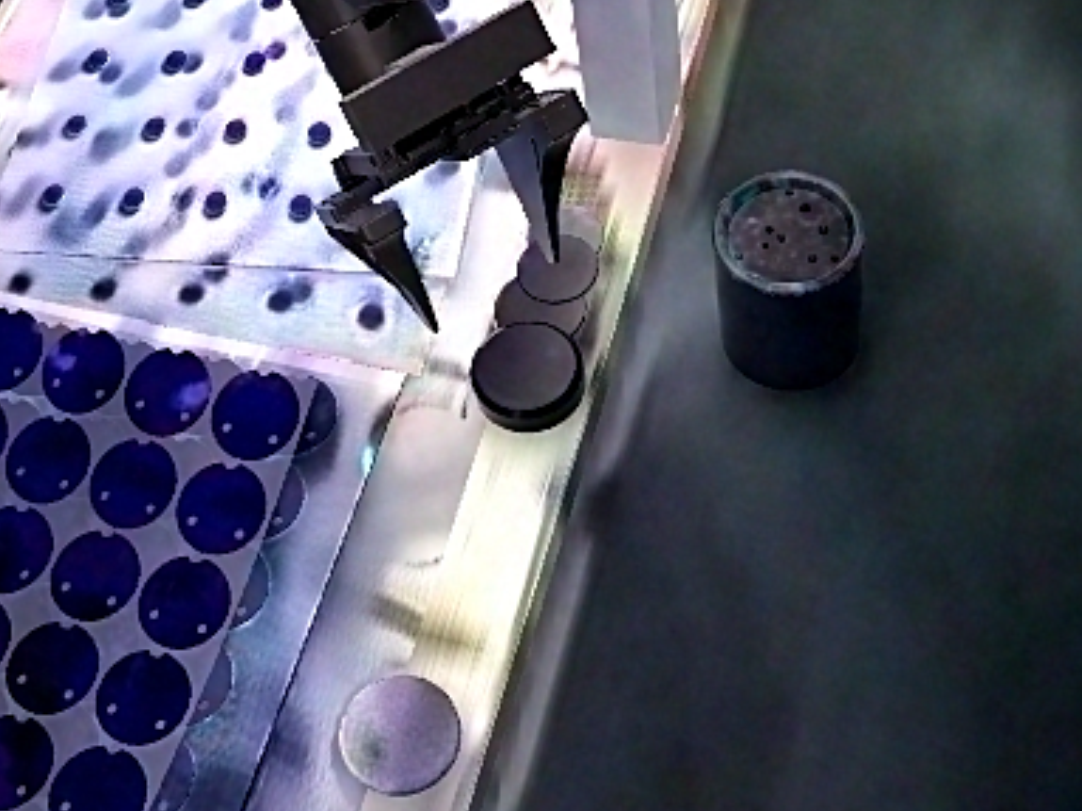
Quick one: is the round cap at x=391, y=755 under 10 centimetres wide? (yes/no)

Yes

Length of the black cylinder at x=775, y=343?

Approx. 11.7 centimetres

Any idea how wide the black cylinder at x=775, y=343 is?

Approx. 7.1 centimetres

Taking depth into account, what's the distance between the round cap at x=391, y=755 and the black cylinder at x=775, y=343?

Approx. 27.4 centimetres

